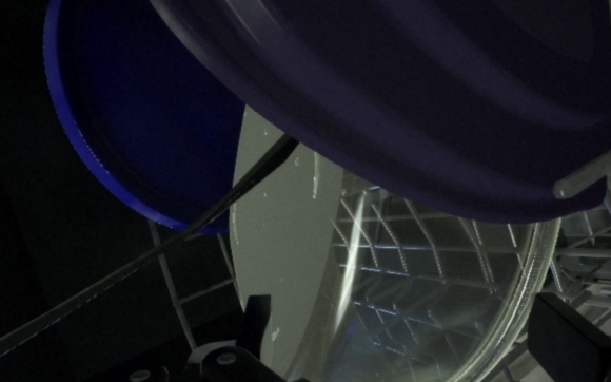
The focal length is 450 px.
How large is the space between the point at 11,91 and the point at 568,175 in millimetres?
972

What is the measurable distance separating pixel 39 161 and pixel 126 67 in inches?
28.76

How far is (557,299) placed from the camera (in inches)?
5.60

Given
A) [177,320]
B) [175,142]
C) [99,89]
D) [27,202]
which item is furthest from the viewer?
[177,320]

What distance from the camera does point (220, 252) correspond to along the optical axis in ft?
3.204

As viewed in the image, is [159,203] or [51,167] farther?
[51,167]

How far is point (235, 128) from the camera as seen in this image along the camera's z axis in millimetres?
286

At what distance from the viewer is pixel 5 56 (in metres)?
0.726

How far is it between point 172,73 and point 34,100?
0.744 metres

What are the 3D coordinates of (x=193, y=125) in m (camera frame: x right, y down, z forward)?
(-0.066, -0.039, 0.263)

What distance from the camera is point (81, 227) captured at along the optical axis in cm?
86.6

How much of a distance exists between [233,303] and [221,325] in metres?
0.086

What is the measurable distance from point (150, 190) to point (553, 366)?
196 mm

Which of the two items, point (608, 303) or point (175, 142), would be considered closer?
point (608, 303)

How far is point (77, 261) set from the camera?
0.858m

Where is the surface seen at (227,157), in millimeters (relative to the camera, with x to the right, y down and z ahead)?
(-49, -21, 279)

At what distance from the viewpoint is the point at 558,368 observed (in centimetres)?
13.2

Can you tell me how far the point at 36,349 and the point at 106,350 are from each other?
300mm

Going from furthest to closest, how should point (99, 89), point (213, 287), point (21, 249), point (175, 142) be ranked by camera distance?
1. point (21, 249)
2. point (213, 287)
3. point (175, 142)
4. point (99, 89)

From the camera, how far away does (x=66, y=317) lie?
843mm

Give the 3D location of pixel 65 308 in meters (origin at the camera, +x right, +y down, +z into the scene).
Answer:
(-0.045, 0.022, 0.084)

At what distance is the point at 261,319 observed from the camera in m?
0.131

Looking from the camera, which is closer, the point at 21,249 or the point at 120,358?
the point at 21,249
